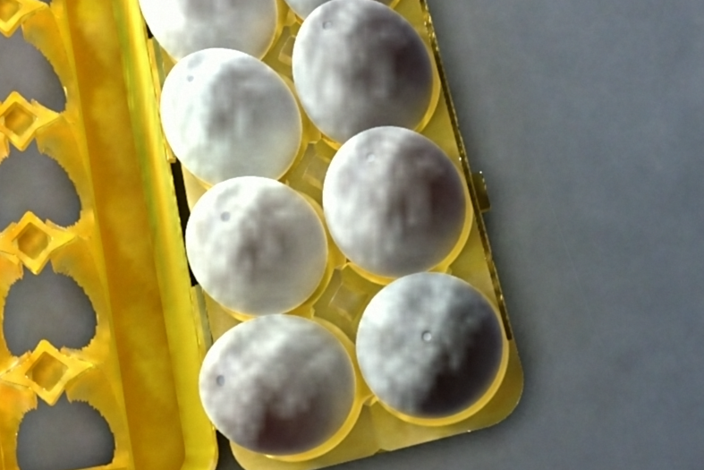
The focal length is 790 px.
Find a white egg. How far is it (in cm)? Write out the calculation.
Position in the image: (413, 210)
Edges: (394, 127), (394, 278)
Size in the image = 278 − 127 = 151 px
Physical size ≈ 4.3 cm
Depth = focal length × physical size / size in the image = 790 × 4.3 / 151 = 22.5 cm
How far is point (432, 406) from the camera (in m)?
0.208
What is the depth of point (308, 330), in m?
0.222
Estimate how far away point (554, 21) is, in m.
0.266
